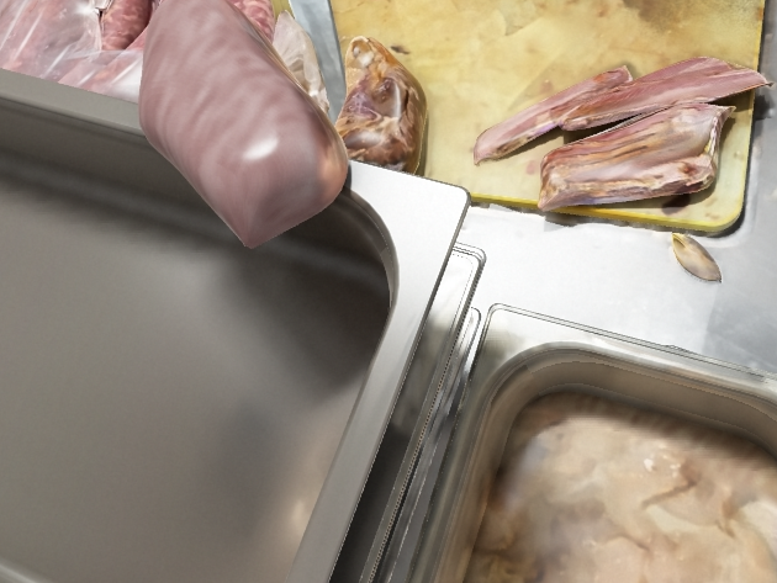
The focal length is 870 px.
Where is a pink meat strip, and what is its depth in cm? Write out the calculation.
Location: (682, 86)
Opposite edges: (577, 106), (752, 69)
Size in the image = √((752 − 577)² + (106 − 69)²) = 179 px
Physical size ≈ 14.9 cm
Depth = focal length × physical size ÷ size in the image = 870 × 14.9 ÷ 179 = 72.4 cm
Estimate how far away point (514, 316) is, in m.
0.623
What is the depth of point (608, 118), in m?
0.733
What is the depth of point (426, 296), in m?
0.437
